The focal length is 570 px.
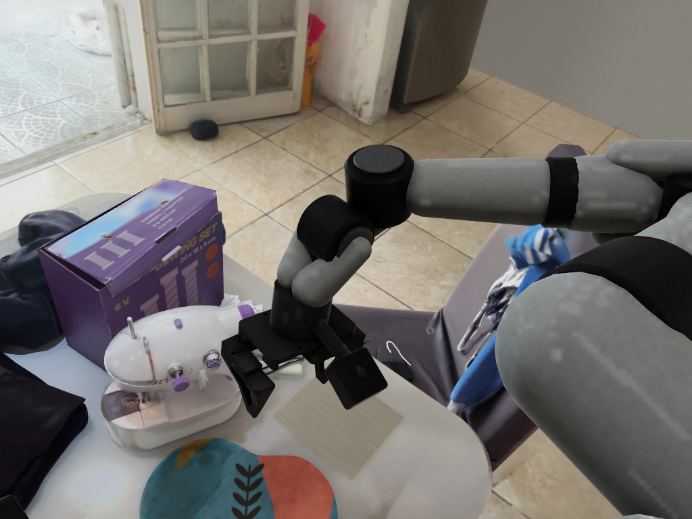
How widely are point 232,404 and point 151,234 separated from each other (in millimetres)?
250

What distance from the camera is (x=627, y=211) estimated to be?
1.563 ft

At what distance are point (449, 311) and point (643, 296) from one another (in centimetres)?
111.7

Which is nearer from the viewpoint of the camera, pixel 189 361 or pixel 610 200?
pixel 610 200

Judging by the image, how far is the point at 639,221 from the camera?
1.577ft

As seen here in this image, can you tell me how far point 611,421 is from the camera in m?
0.249

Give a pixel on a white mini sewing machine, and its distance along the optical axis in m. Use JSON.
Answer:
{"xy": [163, 373], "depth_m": 0.652}

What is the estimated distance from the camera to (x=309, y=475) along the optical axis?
28.99 inches

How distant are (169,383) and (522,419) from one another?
62.4cm

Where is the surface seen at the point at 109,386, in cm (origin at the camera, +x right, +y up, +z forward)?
(-30.5, -16.5, 73.3)

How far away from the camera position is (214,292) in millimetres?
902

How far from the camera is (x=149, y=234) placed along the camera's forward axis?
2.416 ft

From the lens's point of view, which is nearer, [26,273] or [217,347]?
[217,347]

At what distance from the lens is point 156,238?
2.394 ft

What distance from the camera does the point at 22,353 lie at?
0.818 metres

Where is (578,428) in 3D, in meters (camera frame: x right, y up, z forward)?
(0.106, -0.077, 0.260)

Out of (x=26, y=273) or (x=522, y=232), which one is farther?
(x=522, y=232)

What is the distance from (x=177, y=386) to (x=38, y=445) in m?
0.197
